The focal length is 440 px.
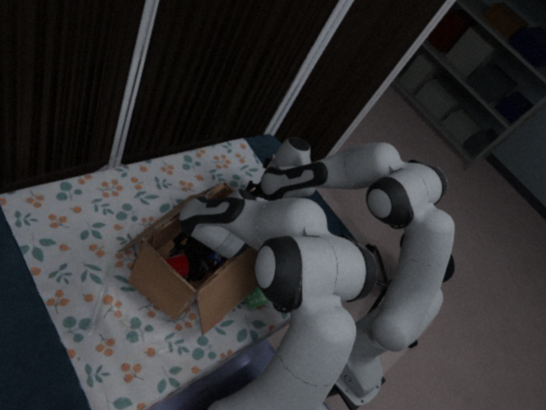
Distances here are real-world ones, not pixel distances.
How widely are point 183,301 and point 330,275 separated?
0.58 metres

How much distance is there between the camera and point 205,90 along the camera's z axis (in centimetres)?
193.4

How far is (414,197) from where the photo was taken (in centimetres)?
97.1

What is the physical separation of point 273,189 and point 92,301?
571 millimetres

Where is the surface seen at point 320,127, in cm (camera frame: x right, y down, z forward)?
(23.1, -38.2, 217.2)

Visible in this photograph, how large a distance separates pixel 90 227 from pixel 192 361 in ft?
1.57

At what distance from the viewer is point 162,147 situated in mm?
2218

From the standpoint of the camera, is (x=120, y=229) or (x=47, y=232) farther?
(x=120, y=229)

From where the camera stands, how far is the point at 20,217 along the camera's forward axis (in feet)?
3.94

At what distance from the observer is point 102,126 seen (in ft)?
6.56

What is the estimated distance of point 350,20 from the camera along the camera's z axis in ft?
5.43

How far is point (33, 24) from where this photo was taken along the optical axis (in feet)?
4.19

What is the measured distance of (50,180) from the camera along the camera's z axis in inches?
76.38

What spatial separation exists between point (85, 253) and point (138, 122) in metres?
1.05

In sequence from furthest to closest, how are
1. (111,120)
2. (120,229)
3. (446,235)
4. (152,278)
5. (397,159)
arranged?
(111,120) > (120,229) > (152,278) > (397,159) > (446,235)

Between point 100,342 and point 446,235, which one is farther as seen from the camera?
point 100,342

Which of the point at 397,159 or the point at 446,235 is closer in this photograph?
the point at 446,235

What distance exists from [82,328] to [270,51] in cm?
122.4

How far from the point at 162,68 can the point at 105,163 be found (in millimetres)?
677

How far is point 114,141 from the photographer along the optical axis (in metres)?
2.18

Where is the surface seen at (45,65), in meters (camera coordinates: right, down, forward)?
(-0.738, -0.453, 1.428)

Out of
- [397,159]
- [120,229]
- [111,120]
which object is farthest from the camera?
[111,120]

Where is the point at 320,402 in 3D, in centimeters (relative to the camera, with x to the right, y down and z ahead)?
(7.7, 32.4, 72.1)
